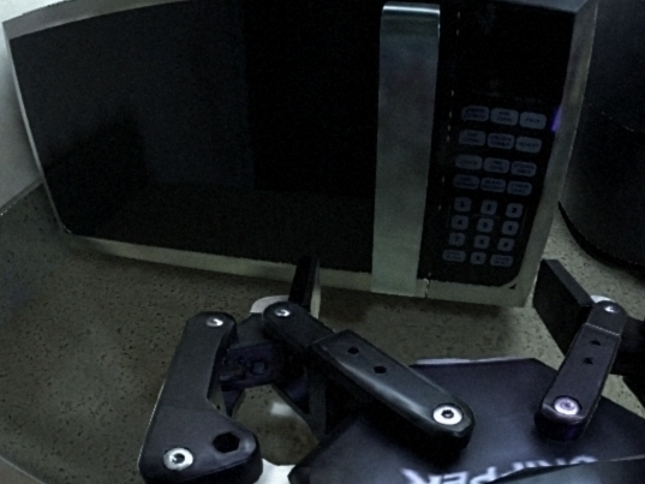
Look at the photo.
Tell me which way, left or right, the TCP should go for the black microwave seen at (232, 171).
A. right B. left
B
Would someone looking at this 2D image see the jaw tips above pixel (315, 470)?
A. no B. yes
B
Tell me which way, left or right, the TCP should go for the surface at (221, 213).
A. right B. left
B
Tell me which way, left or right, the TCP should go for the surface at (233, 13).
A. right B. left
B
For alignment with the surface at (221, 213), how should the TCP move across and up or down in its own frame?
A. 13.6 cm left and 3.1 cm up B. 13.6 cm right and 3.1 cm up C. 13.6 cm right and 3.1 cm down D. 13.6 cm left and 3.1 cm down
D
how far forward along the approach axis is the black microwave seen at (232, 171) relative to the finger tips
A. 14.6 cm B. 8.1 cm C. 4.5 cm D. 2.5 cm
A
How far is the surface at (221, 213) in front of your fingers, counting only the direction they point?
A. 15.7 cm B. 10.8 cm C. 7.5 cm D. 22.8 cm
A
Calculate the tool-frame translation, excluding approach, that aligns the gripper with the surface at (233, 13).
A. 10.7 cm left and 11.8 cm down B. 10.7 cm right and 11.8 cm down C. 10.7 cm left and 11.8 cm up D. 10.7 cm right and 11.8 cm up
C
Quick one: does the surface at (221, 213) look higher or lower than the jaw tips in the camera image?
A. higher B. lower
A
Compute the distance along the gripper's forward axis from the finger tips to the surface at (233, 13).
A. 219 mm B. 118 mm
B
